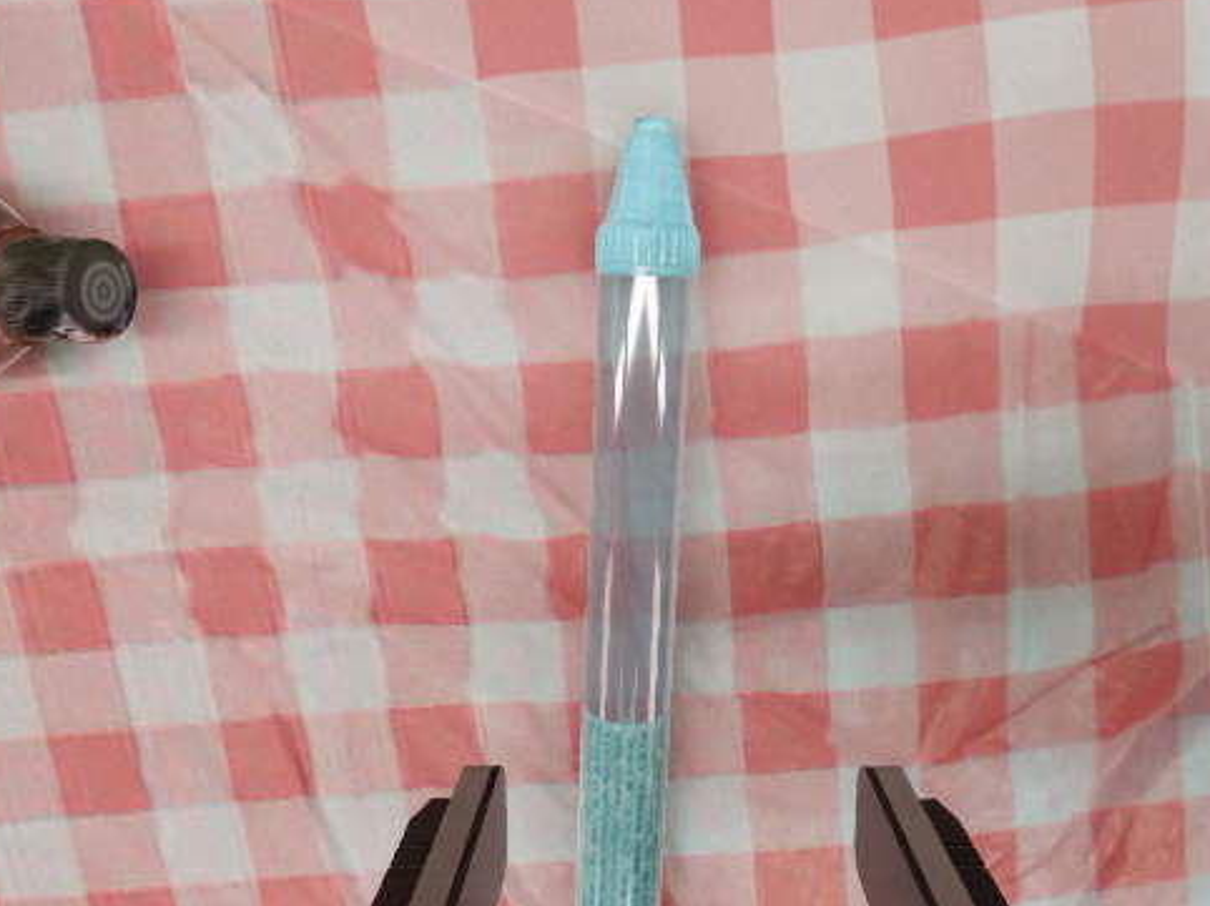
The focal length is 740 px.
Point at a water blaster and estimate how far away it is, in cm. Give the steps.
Pixel: (631, 415)
Opposite edges: (587, 611), (674, 614)
Apparent size = √((674 - 587)² + (614 - 611)²) = 87 px
Actual size ≈ 2.7 cm
Depth = focal length × actual size / apparent size = 740 × 2.7 / 87 = 23.0 cm
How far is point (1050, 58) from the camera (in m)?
0.228
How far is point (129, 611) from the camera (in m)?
0.255
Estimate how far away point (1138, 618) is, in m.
0.253
